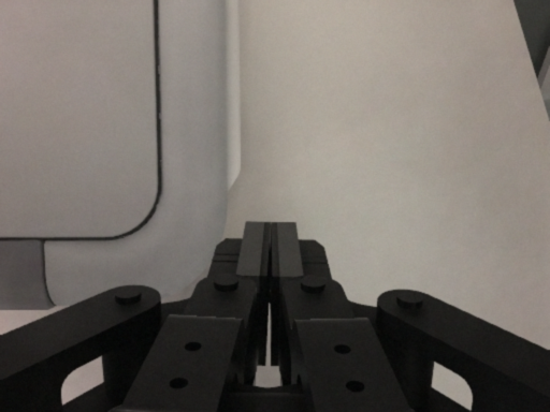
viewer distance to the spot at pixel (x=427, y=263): 530 mm
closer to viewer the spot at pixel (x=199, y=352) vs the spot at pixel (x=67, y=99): the spot at pixel (x=199, y=352)
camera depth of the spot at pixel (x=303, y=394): 86 mm
